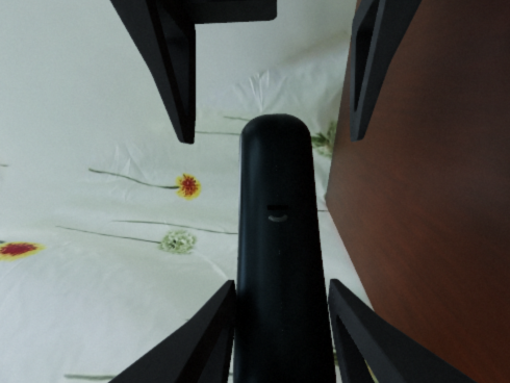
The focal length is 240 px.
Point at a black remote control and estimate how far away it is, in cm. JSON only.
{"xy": [281, 321], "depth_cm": 9.8}
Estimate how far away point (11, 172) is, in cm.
58.1
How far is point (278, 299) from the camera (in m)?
0.102
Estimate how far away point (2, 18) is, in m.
0.463
